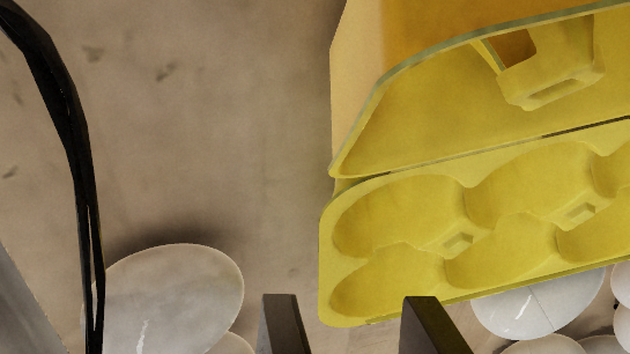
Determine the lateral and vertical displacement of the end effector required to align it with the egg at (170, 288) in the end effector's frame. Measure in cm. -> 4.5 centimetres to the left, then 2.6 centimetres down
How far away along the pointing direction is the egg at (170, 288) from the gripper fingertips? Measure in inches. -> roughly 3.8 inches
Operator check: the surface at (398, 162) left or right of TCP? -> right
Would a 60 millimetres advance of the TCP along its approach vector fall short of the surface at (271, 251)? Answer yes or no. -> yes
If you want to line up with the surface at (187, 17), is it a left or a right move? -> left
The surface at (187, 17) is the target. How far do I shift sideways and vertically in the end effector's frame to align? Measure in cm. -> 3.5 centimetres to the left, then 6.5 centimetres up
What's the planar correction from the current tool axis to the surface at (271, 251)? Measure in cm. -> 0.8 centimetres to the left, then 3.1 centimetres down
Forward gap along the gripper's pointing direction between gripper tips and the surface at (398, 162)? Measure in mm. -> roughly 71 millimetres
